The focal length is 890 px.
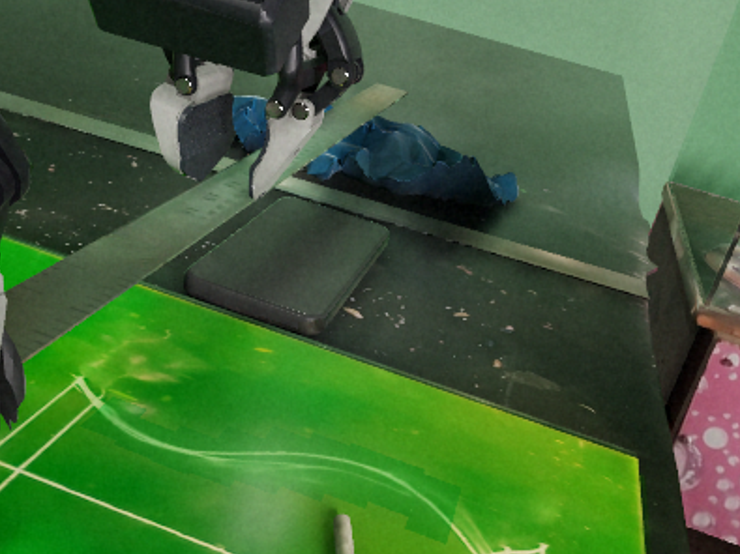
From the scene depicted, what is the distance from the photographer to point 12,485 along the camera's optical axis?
0.284m

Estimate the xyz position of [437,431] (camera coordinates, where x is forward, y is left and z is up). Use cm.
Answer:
(37.7, -2.8, -6.5)

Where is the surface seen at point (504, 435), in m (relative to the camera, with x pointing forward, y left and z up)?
(0.388, -0.058, -0.068)

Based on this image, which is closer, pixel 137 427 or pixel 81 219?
pixel 137 427

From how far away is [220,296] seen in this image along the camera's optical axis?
44.7cm

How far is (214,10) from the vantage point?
269 mm

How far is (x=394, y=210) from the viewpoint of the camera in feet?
2.133

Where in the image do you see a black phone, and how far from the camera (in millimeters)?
(334, 247), 530 millimeters

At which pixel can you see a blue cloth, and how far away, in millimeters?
(444,178), 662 millimeters

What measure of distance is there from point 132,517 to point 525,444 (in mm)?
175

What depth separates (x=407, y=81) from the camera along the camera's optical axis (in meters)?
1.151

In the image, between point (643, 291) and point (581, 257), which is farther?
point (581, 257)

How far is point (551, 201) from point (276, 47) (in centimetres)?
54.5

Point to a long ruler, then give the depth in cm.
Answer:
[574,268], 63.0 cm

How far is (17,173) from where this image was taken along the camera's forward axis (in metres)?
0.142

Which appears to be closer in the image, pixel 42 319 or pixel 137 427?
pixel 42 319

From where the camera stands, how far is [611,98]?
1451 millimetres

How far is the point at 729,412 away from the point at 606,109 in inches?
26.63

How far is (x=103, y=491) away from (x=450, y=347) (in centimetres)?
22.6

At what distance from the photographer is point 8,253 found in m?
0.427
